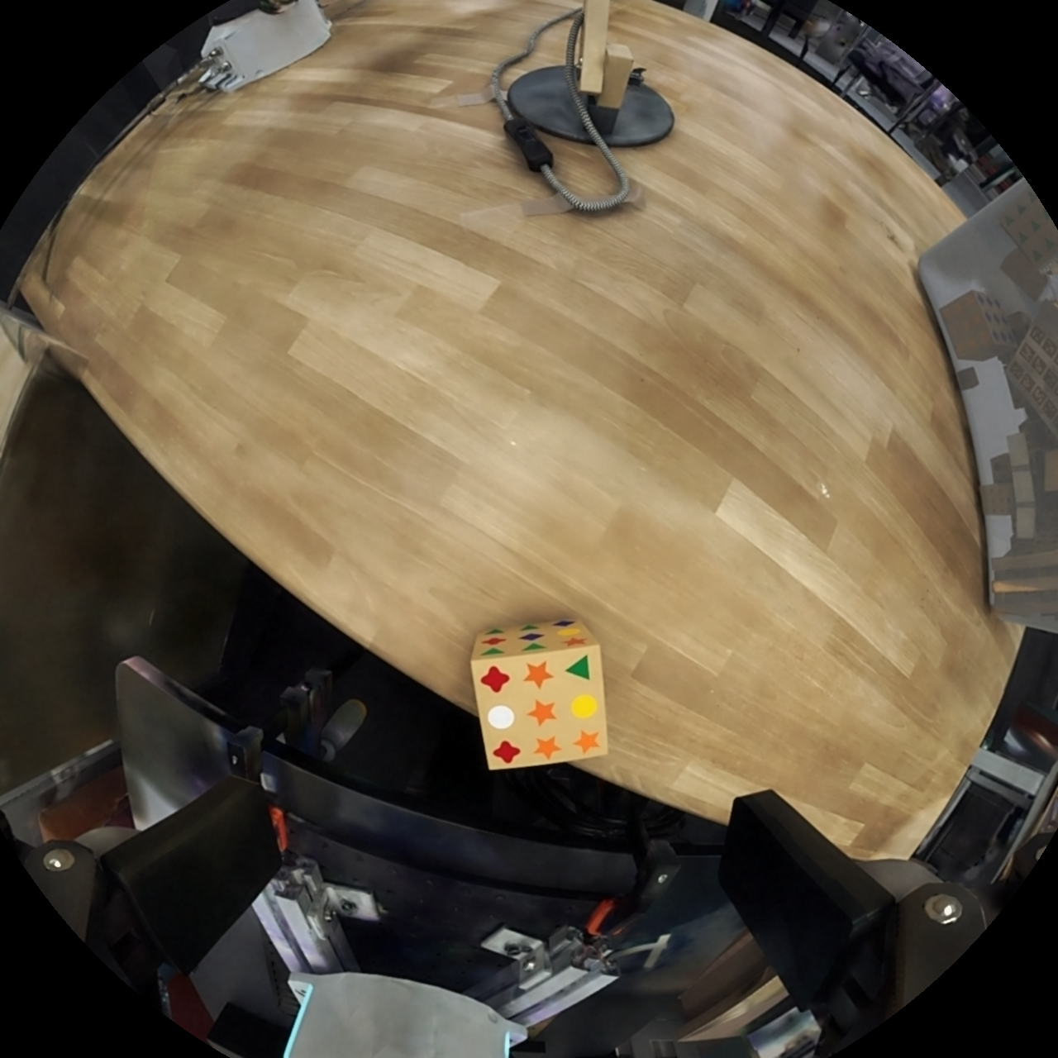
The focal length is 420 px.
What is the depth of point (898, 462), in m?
0.240
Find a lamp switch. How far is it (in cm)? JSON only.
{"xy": [536, 149], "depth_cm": 21.3}
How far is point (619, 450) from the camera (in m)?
0.231
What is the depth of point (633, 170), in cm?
23.3
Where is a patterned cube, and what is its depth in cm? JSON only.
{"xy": [521, 696], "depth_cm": 17.3}
